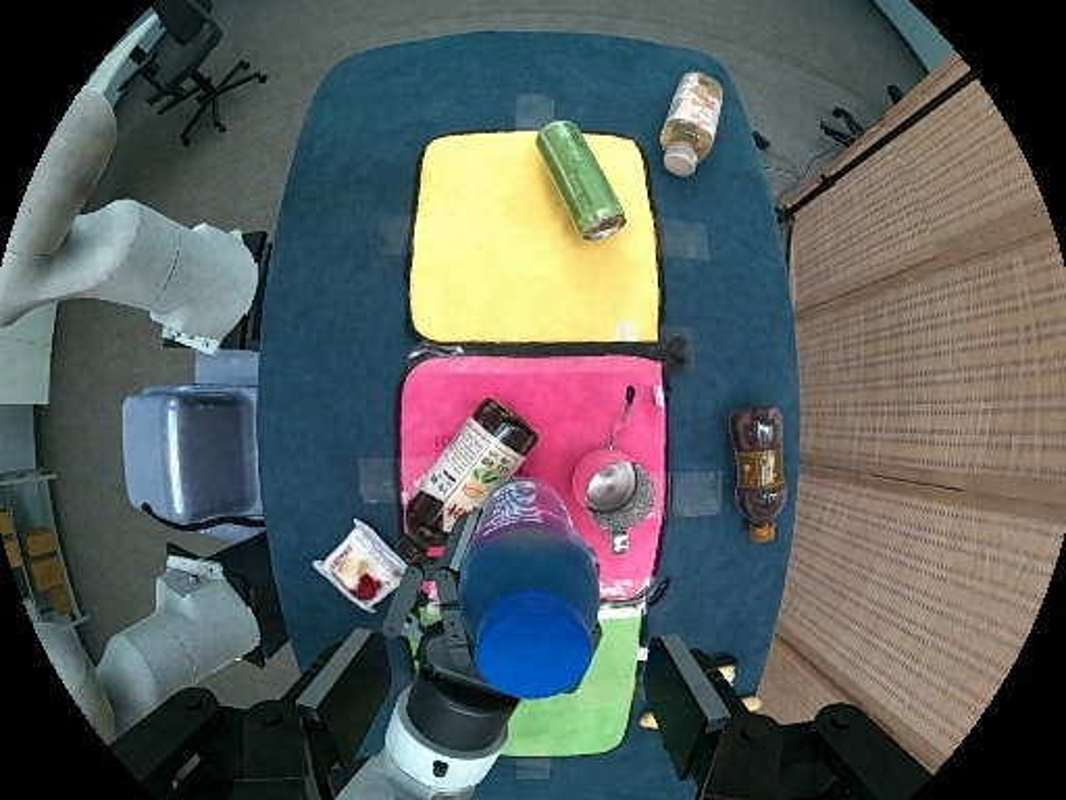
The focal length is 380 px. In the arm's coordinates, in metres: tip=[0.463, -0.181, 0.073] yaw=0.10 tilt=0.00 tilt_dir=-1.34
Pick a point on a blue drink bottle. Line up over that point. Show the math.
Blue drink bottle: at (517, 548)
Spot straight below the gripper: (517, 631)
Gap right in the image ≈ -0.001 m
Gap up in the image ≈ 0.015 m
Image right, in the arm's axes = (cos(yaw), sin(yaw)) = (cos(0.10), sin(0.10)) = (0.995, 0.100)
Image up, in the arm's axes = (-sin(yaw), cos(yaw)) = (-0.100, 0.995)
Move = gap right * image right + gap up * image up = -0.001 * (0.995, 0.100) + 0.015 * (-0.100, 0.995) = (-0.002, 0.015) m
New position = tip + move = (0.463, -0.181) + (-0.002, 0.015) = (0.461, -0.166) m
Distance to move = sqrt((-0.002)^2 + 0.015^2) = 0.015 m
Lined up already (within 0.02 m)? 0.015 < 0.02, so yes
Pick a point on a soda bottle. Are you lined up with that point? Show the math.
Soda bottle: at (758, 453)
Spot straight below the gripper: (517, 631)
Gap right in the image ≈ 0.243 m
Gap up in the image ≈ 0.024 m
Image right, in the arm's axes = (cos(yaw), sin(yaw)) = (cos(0.10), sin(0.10)) = (0.995, 0.100)
Image up, in the arm's axes = (-sin(yaw), cos(yaw)) = (-0.100, 0.995)
Move = gap right * image right + gap up * image up = 0.243 * (0.995, 0.100) + 0.024 * (-0.100, 0.995) = (0.239, 0.048) m
New position = tip + move = (0.463, -0.181) + (0.239, 0.048) = (0.702, -0.133) m
Distance to move = sqrt(0.239^2 + 0.048^2) = 0.244 m
Lined up (within 0.02 m)? 0.244 >= 0.02, so no
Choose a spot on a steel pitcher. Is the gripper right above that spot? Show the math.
Steel pitcher: at (617, 486)
Spot straight below the gripper: (517, 631)
Gap right in the image ≈ 0.096 m
Gap up in the image ≈ -0.014 m (as if seen from straight overhead; perspective puts the point's pixel above the landing spot)
Image right, in the arm's axes = (cos(yaw), sin(yaw)) = (cos(0.10), sin(0.10)) = (0.995, 0.100)
Image up, in the arm's axes = (-sin(yaw), cos(yaw)) = (-0.100, 0.995)
Move = gap right * image right + gap up * image up = 0.096 * (0.995, 0.100) + (-0.014) * (-0.100, 0.995) = (0.097, -0.004) m
New position = tip + move = (0.463, -0.181) + (0.097, -0.004) = (0.560, -0.185) m
Distance to move = sqrt(0.097^2 + (-0.004)^2) = 0.097 m
Lined up (within 0.02 m)? 0.097 >= 0.02, so no
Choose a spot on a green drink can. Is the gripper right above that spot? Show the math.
Green drink can: at (567, 157)
Spot straight below the gripper: (517, 631)
Gap right in the image ≈ 0.040 m
Gap up in the image ≈ 0.343 m
Image right, in the arm's axes = (cos(yaw), sin(yaw)) = (cos(0.10), sin(0.10)) = (0.995, 0.100)
Image up, in the arm's axes = (-sin(yaw), cos(yaw)) = (-0.100, 0.995)
Move = gap right * image right + gap up * image up = 0.040 * (0.995, 0.100) + 0.343 * (-0.100, 0.995) = (0.005, 0.345) m
New position = tip + move = (0.463, -0.181) + (0.005, 0.345) = (0.468, 0.164) m
Distance to move = sqrt(0.005^2 + 0.345^2) = 0.345 m
Lined up (within 0.02 m)? 0.345 >= 0.02, so no
